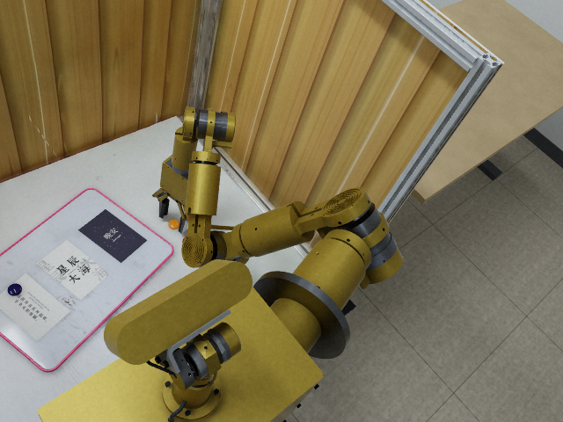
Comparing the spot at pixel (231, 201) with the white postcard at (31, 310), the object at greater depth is the spot at pixel (231, 201).
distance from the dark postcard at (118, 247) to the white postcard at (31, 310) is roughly 0.248 m
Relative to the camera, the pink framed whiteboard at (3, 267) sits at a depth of 1.219 m.
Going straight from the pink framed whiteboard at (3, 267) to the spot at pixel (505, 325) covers 2.085 m.
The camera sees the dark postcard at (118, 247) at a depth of 1.320 m.
